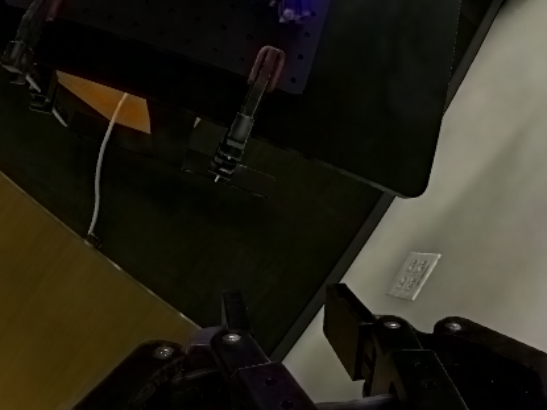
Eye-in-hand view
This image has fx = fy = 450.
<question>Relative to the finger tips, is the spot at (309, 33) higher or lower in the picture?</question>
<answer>Higher</answer>
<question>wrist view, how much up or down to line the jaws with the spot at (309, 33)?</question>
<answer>Up by 15.6 cm</answer>
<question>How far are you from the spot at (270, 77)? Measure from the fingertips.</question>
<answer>26.2 cm</answer>
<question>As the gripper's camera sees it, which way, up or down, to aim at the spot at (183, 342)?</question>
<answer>Down</answer>
